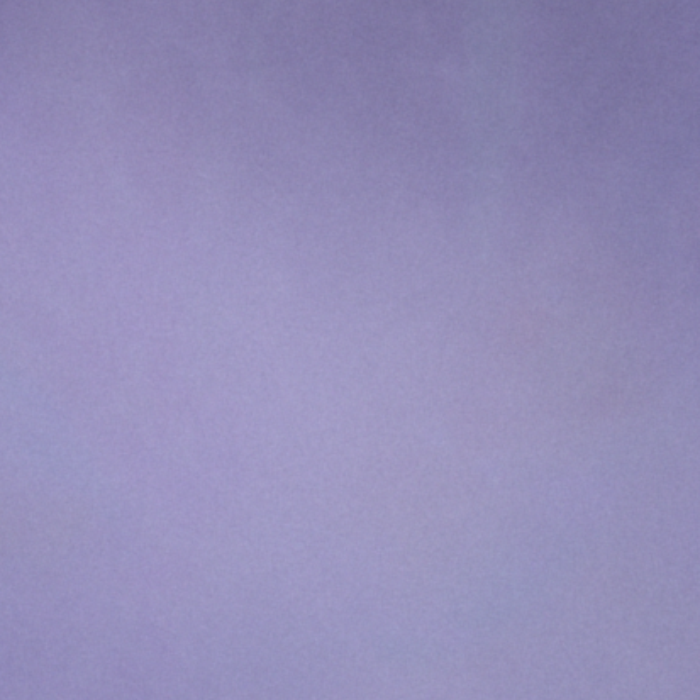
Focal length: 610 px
(1) Would you say point [270, 660] or point [683, 433] is farther from the camera? Answer in a sentence.
Solution: Comparing point [270, 660] with point [683, 433], the object at greater depth is point [270, 660].
(2) Identify the one closer to the camera: point [487, 580] or point [672, 82]. Answer in a sentence.
Solution: Comparing point [487, 580] with point [672, 82], the nearer to the camera is point [672, 82].
(3) I'm wondering how far point [487, 580] is from point [412, 500]. [cm] Answer in a sentence.
Solution: Point [412, 500] and point [487, 580] are 4.0 centimetres apart.
